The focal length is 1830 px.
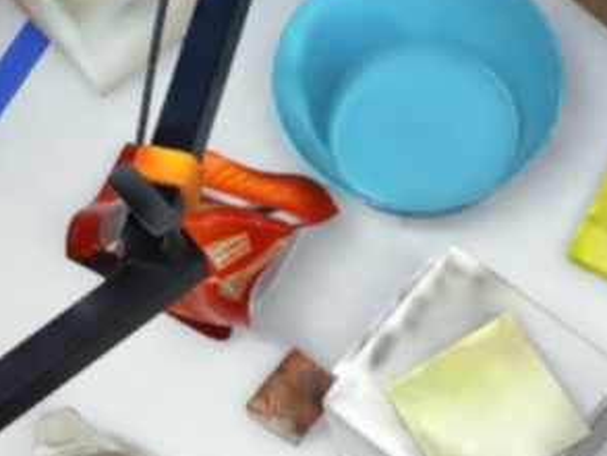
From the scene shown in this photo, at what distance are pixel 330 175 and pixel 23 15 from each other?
0.267 m

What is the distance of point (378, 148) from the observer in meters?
1.168

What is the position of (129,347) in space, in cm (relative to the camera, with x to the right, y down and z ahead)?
(-10.8, 7.4, 113.1)

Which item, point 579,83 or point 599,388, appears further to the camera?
point 579,83

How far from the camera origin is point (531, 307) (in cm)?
96.8

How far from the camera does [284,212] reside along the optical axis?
1.088m

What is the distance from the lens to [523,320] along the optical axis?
966 millimetres

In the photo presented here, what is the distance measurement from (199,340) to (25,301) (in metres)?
0.115

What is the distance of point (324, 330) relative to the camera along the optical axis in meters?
1.124

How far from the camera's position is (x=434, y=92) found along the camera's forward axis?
1181mm

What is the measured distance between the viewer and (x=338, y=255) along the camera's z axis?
1143 millimetres

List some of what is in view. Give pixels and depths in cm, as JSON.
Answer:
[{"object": "blue bowl", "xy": [396, 61], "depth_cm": 119.2}, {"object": "wooden shape sorter box", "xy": [92, 32], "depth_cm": 113.7}]

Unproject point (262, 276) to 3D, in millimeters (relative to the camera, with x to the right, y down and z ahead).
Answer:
(-24, 29, 1073)

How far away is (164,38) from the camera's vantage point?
1.202 metres

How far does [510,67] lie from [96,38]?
0.860 feet

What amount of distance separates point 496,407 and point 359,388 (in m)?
0.074
